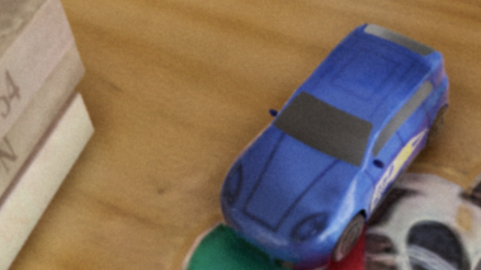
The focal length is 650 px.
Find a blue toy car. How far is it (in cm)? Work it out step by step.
Location: (364, 126)
Edges: (252, 255), (416, 40)
Apparent span = √((416 - 252)² + (255 - 40)²) = 270 px
Physical span ≈ 6.5 cm
Distance from the camera = focal length · physical span / apparent span = 650 · 6.5 / 270 = 15.6 cm
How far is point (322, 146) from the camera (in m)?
0.142
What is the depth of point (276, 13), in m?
0.206
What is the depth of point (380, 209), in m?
0.155
